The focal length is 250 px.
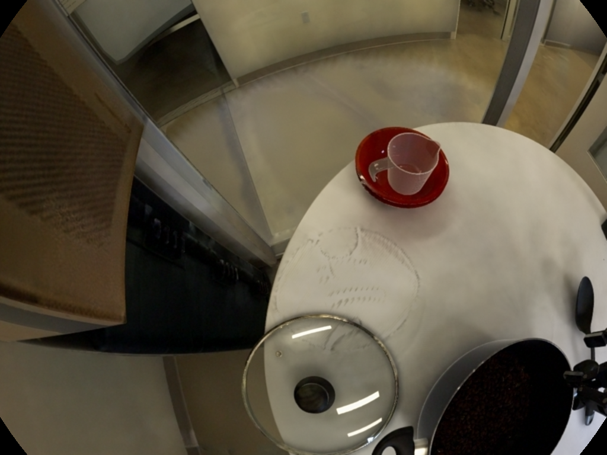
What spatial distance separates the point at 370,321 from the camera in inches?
13.95

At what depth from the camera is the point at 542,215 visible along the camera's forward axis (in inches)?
13.39

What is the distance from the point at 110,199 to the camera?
0.253 m

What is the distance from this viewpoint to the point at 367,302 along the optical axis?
1.207ft

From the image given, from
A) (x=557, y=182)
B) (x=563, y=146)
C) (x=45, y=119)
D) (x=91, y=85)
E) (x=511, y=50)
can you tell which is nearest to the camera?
(x=45, y=119)

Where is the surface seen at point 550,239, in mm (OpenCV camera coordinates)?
(497, 24, 318)

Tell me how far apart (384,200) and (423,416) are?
0.329 m

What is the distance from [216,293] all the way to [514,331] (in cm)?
71.2

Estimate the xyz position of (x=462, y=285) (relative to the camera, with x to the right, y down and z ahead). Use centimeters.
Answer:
(26.1, 9.6, 34.1)

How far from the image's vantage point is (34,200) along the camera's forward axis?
0.441 feet

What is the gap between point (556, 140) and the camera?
0.953 metres

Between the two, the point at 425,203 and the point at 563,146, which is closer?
the point at 425,203

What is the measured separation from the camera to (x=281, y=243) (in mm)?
1186

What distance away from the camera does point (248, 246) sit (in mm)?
923

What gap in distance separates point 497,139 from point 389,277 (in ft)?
1.424

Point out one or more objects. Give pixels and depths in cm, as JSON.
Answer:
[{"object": "glass pot lid", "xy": [353, 377], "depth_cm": 30.1}, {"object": "clear plastic cup", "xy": [406, 162], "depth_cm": 41.8}, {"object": "black pot", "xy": [541, 366], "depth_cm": 21.6}, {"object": "coffee beans", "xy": [439, 428], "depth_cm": 24.6}]

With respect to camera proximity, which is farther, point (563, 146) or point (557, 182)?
point (563, 146)

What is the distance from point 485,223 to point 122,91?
2.388 ft
